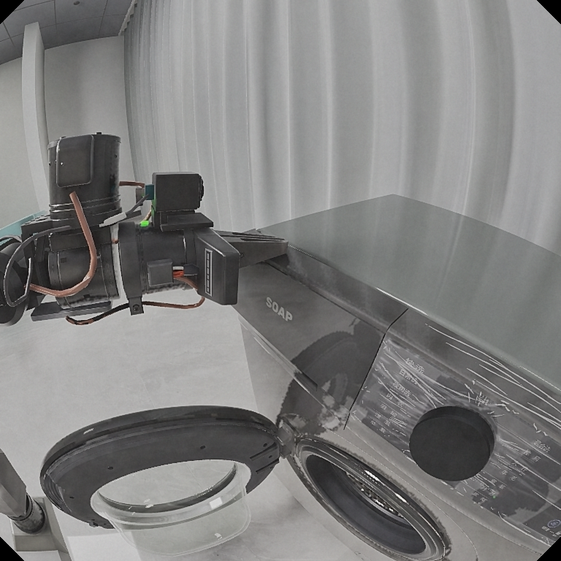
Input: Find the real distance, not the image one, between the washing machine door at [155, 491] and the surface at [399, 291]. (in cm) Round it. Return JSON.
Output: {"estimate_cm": 39}
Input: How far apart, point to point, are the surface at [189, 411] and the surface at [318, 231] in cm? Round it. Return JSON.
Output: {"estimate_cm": 28}
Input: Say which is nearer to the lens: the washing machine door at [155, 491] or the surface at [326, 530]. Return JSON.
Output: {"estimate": "washing machine door at [155, 491]"}
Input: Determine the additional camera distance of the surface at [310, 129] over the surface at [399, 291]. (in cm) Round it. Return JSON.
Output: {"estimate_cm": 55}
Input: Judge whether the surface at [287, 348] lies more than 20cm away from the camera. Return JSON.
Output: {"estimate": true}
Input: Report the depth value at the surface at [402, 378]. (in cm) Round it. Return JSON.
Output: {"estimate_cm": 16}
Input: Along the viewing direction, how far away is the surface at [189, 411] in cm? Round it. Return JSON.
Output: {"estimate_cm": 28}
